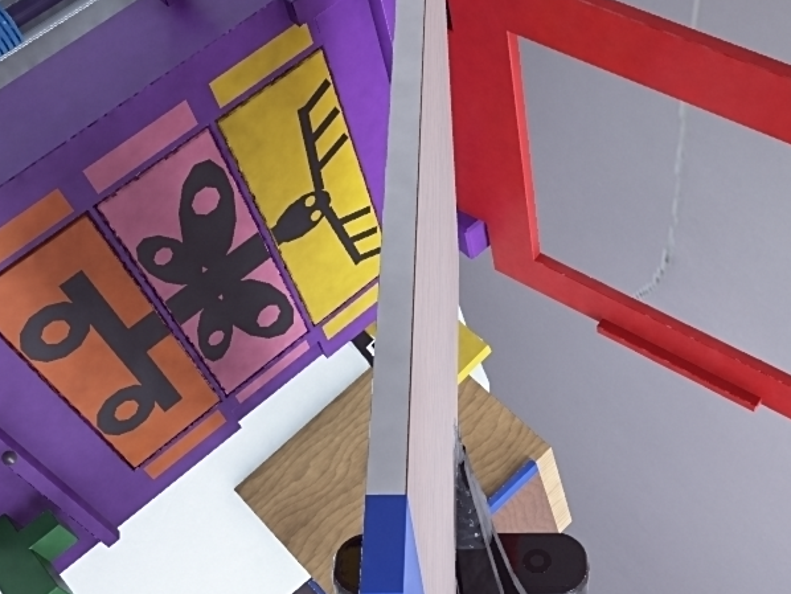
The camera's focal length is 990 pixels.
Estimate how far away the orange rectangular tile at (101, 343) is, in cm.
26.5
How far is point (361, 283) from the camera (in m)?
0.334
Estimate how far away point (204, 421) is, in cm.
32.2
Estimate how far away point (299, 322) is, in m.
0.324
